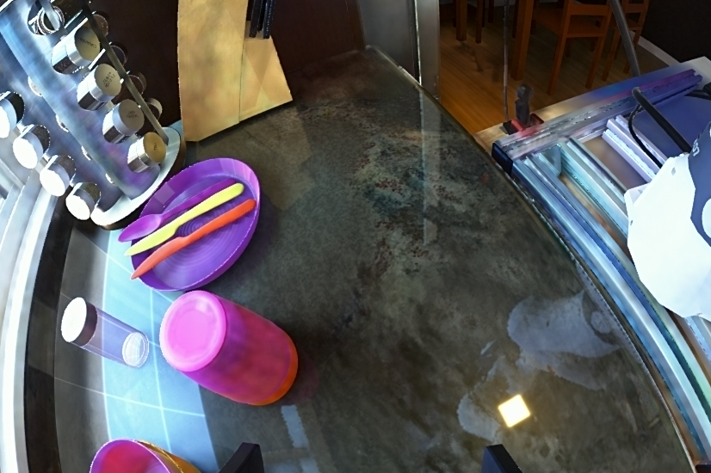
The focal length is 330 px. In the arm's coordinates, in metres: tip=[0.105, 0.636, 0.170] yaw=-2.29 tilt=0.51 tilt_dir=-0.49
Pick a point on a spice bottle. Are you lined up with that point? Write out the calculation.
Spice bottle: pixel (120, 341)
Where the gripper would land: (394, 440)
Offset right in the image ~ -0.253 m
Offset up in the image ~ 0.055 m
Image right, in the arm's axes = (cos(yaw), sin(yaw)) = (cos(-2.29), sin(-2.29)) = (-0.659, -0.752)
Image up, in the arm's axes = (-sin(yaw), cos(yaw)) = (0.752, -0.659)
Move = offset right * image right + offset up * image up = -0.253 * (-0.659, -0.752) + 0.055 * (0.752, -0.659) = (0.208, 0.154) m
New position = tip + move = (0.105, 0.636) + (0.208, 0.154) = (0.313, 0.790) m
Length of the move = sqrt(0.208**2 + 0.154**2) = 0.259 m
Lined up (within 0.02 m)? 0.259 >= 0.02, so no
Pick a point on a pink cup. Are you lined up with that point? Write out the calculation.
Pink cup: pixel (237, 359)
Where the gripper would land: (394, 440)
Offset right in the image ~ -0.091 m
Offset up in the image ~ 0.048 m
Image right, in the arm's axes = (cos(yaw), sin(yaw)) = (cos(-2.29), sin(-2.29)) = (-0.659, -0.752)
Image up, in the arm's axes = (-sin(yaw), cos(yaw)) = (0.752, -0.659)
Move = offset right * image right + offset up * image up = -0.091 * (-0.659, -0.752) + 0.048 * (0.752, -0.659) = (0.096, 0.037) m
New position = tip + move = (0.105, 0.636) + (0.096, 0.037) = (0.201, 0.673) m
Length of the move = sqrt(0.096**2 + 0.037**2) = 0.103 m
Lined up (within 0.02 m)? 0.103 >= 0.02, so no
